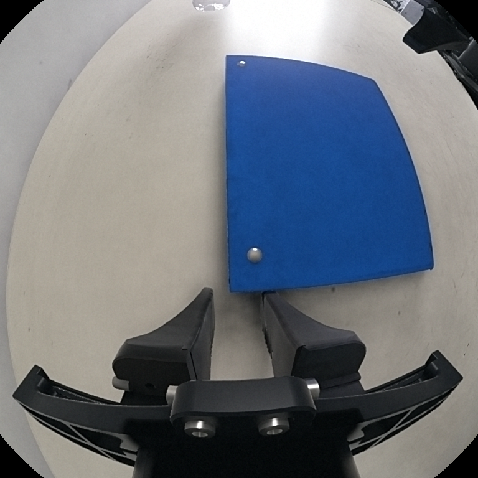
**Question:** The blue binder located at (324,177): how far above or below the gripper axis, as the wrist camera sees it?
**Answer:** up: 7.0 centimeters

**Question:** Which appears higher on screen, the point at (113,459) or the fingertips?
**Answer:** the fingertips

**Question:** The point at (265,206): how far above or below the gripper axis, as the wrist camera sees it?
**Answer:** up: 5.2 centimeters

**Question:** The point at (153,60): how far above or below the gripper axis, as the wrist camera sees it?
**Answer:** up: 21.4 centimeters

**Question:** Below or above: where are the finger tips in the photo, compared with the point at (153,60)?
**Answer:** below

